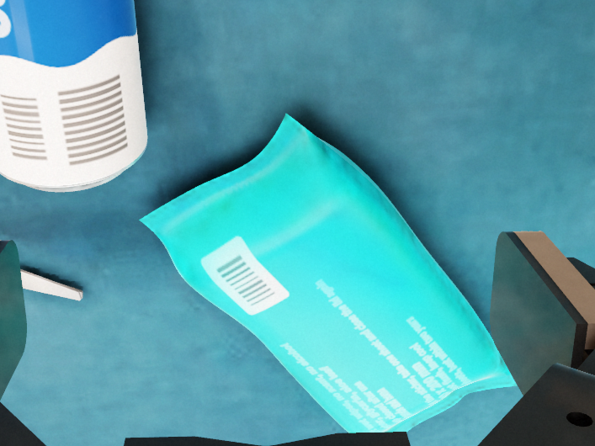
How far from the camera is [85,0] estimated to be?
0.285 metres

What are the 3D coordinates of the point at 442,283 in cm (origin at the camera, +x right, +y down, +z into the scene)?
(7.1, 3.0, 41.3)

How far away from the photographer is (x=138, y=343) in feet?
1.507

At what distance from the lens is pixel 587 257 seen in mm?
449

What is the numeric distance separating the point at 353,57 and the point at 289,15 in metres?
0.035

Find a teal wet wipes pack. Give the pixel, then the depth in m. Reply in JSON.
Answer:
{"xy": [313, 277], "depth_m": 0.388}

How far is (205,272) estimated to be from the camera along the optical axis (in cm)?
38.6

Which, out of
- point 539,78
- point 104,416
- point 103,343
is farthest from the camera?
point 104,416

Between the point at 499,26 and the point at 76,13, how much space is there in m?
0.186

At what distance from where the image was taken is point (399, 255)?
0.391 metres

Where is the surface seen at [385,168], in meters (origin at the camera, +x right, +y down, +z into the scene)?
(0.042, -0.027, 0.406)

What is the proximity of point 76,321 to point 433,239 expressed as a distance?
0.642ft

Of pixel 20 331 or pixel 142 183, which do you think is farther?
pixel 142 183

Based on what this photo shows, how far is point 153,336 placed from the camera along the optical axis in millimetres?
457

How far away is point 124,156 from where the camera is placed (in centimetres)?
32.9

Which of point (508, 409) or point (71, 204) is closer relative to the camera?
point (71, 204)

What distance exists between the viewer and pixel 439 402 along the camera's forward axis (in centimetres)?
47.5

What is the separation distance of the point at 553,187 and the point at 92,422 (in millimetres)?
294
